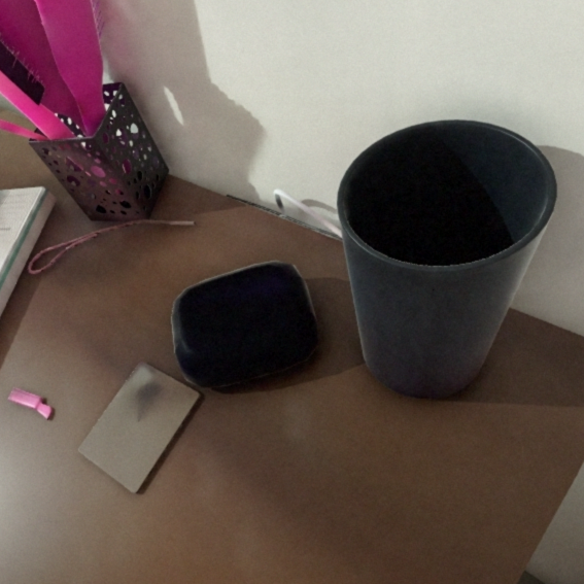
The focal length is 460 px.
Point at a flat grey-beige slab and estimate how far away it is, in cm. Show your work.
Position in the image: (129, 446)
Opposite edges: (107, 472), (169, 376)
Size in pixels = sqrt((169 - 107)^2 + (472 - 376)^2) = 114 px
Real size: about 8.4 cm
Depth = focal length * real size / size in pixels = 460 * 8.4 / 114 = 33.9 cm
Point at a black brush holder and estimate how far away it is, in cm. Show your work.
Position in the image: (150, 177)
Opposite edges: (67, 191), (151, 135)
Size in pixels = sqrt((151 - 67)^2 + (191 - 135)^2) = 101 px
Real size: about 9.7 cm
Depth = focal length * real size / size in pixels = 460 * 9.7 / 101 = 44.2 cm
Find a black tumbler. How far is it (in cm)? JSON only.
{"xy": [439, 300], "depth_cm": 19.5}
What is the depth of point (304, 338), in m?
0.317
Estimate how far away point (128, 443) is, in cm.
34.6
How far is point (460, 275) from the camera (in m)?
0.178
